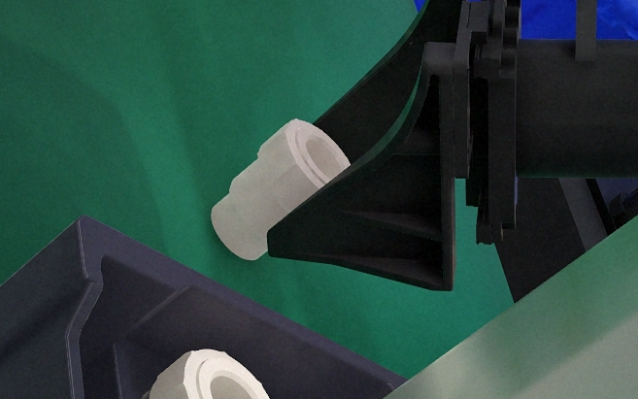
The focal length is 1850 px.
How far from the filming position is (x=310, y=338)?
0.64 m

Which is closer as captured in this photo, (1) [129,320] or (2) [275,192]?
(1) [129,320]

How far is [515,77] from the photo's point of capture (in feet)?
2.37

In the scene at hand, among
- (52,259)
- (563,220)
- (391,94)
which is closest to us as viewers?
(52,259)

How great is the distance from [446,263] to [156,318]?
16.0 centimetres

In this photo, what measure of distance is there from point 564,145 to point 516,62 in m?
0.04

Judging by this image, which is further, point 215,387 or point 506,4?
point 506,4

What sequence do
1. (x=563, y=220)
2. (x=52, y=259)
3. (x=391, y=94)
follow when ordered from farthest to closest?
(x=563, y=220) → (x=391, y=94) → (x=52, y=259)

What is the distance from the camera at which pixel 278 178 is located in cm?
77.2

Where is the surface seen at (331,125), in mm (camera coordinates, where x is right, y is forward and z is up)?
(6, 823, 33)

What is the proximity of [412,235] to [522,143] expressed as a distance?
5.8 centimetres

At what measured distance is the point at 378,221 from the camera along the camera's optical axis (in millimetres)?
741

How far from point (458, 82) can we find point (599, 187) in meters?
0.50

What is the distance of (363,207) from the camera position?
2.449 feet

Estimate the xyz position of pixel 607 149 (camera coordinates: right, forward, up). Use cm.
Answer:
(11.5, 73.7, 2.0)

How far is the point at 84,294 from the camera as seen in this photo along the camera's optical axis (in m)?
0.56

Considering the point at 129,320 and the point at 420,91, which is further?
the point at 420,91

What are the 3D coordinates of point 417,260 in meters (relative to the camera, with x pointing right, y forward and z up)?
(0.040, 0.754, -0.025)

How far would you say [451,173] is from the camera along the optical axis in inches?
28.03

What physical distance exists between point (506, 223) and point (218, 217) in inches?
4.99

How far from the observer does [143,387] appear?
23.94 inches

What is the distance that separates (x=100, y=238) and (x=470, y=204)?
0.831 ft

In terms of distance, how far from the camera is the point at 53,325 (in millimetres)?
565
